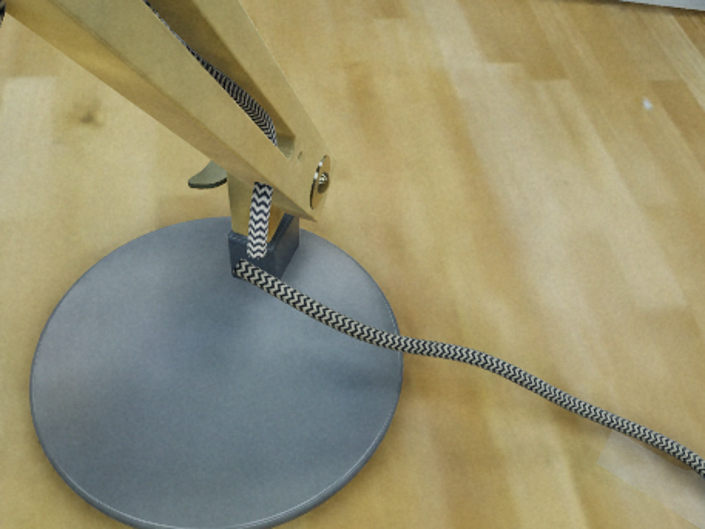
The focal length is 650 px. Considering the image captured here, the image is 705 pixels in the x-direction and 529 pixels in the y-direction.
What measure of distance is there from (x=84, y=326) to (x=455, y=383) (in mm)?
157

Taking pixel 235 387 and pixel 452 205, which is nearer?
pixel 235 387

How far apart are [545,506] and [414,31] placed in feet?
1.03

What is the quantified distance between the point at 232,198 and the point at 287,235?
0.117ft

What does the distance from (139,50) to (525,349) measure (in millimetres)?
226

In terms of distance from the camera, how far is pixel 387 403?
0.26 meters

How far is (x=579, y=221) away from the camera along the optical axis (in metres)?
0.34

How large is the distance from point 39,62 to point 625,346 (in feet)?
1.16

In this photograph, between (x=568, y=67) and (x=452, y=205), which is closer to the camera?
(x=452, y=205)

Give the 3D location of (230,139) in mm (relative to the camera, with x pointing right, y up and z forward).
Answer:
(-28, 29, 157)

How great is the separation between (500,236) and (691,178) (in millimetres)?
131

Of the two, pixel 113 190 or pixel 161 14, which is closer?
pixel 161 14

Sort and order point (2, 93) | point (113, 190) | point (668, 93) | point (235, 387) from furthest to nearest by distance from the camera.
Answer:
point (668, 93) → point (2, 93) → point (113, 190) → point (235, 387)

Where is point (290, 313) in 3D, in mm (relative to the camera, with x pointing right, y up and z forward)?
(-27, -22, 286)

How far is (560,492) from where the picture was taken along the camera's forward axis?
0.25 metres

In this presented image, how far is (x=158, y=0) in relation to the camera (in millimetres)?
127

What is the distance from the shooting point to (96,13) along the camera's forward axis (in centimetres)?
9.6

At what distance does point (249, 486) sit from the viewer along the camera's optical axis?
0.788ft

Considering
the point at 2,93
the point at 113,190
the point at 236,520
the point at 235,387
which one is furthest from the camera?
the point at 2,93

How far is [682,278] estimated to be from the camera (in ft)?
1.06

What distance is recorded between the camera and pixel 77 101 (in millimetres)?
372

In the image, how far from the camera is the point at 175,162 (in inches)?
13.71

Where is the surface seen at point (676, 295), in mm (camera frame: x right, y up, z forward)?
(161, -15, 316)
